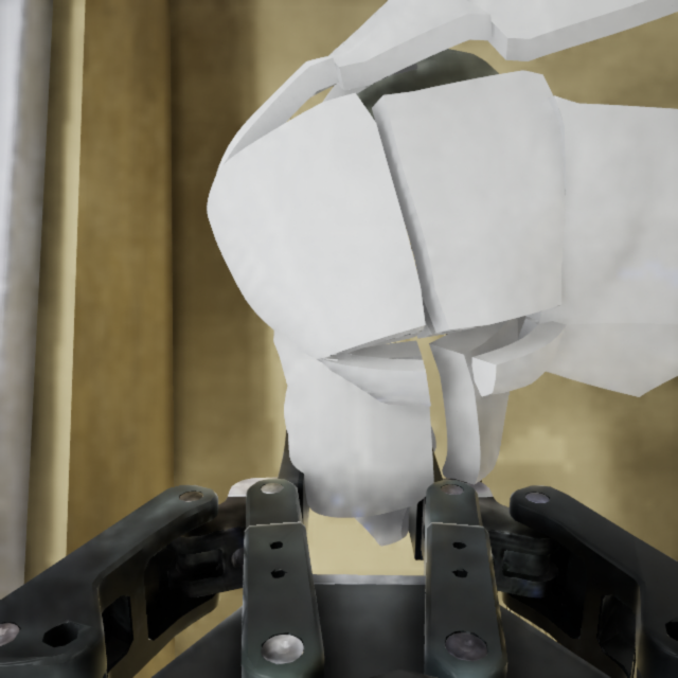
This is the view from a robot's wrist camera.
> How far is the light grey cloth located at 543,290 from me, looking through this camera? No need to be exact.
15 centimetres
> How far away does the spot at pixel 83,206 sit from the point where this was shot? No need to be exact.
23 centimetres
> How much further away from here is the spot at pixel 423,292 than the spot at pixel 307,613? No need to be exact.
5 centimetres
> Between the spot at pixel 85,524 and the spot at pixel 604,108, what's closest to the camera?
the spot at pixel 604,108
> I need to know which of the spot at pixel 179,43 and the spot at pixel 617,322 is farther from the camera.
the spot at pixel 179,43
